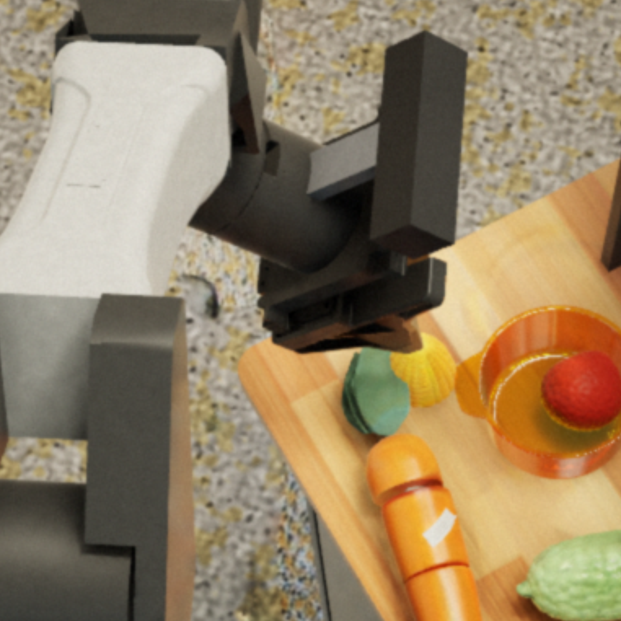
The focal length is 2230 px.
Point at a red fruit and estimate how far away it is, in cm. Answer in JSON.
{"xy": [569, 383], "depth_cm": 109.8}
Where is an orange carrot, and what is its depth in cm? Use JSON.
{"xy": [436, 532], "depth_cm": 107.2}
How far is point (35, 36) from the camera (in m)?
1.90
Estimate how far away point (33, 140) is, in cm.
185.3
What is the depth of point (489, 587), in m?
1.10
